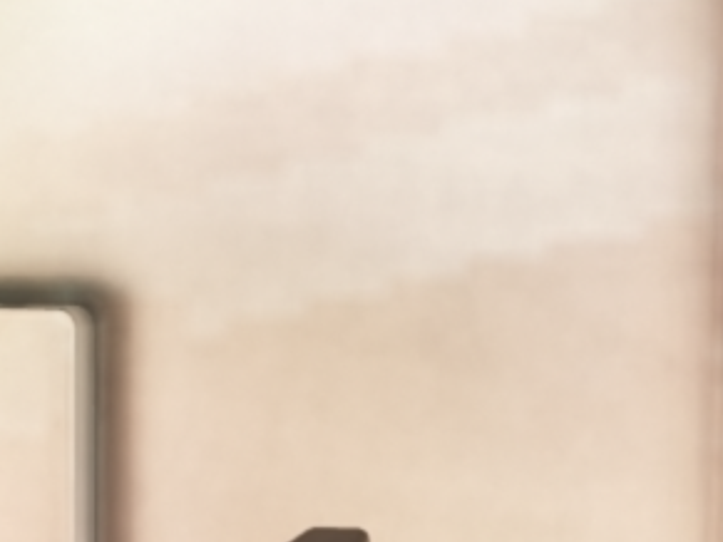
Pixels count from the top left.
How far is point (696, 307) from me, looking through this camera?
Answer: Around 0.165 m.
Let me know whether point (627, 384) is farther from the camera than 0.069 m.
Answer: Yes.
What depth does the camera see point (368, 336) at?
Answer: Around 0.167 m.
